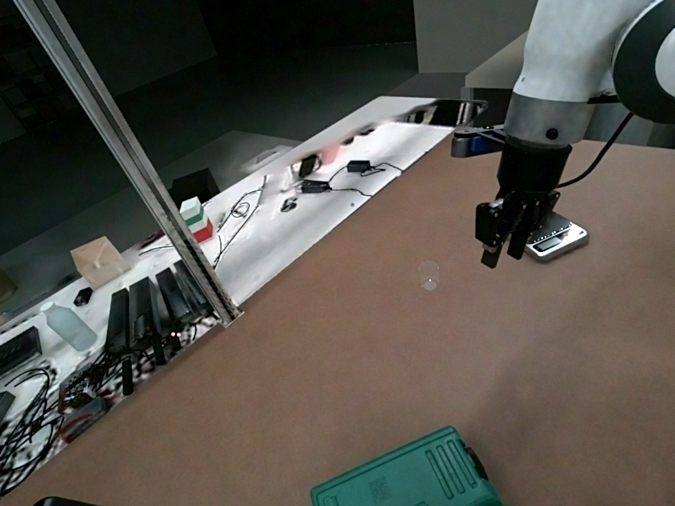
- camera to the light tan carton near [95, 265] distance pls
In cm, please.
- Maybe 119.4 centimeters.
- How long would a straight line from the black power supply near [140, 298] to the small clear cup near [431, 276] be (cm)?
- They're about 82.1 centimeters apart.
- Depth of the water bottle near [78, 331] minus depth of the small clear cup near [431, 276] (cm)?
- 14.4 centimeters more distance.
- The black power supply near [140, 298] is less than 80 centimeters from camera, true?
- no
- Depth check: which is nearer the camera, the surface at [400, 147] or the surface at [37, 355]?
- That would be the surface at [37, 355].
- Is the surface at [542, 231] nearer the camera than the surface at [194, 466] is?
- no
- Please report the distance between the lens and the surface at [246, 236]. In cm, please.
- The surface at [246, 236] sits about 126.8 centimeters away.
